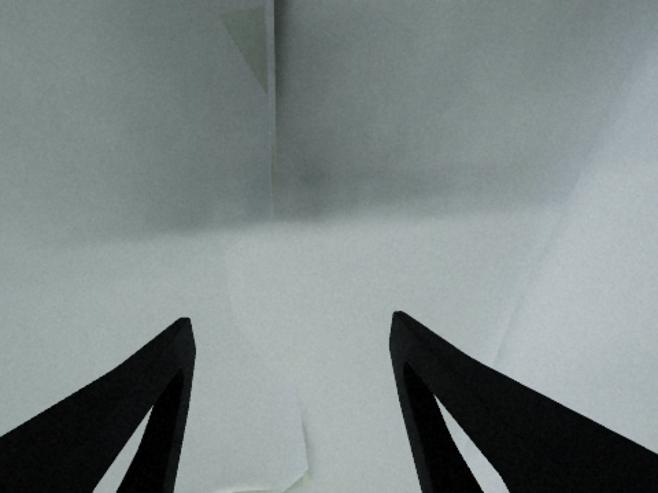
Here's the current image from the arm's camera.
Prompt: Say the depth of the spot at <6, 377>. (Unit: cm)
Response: About 17.9 centimetres from the camera.

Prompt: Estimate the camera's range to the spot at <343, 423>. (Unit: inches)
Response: Depth: 8.8 inches.

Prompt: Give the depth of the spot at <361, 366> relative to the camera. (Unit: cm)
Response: Close to 20.2 centimetres.

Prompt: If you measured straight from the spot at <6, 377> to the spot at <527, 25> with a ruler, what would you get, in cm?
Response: It's about 26.1 centimetres.

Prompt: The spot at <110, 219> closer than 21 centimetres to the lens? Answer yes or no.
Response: Yes.

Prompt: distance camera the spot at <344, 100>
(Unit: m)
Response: About 0.135 metres from the camera.

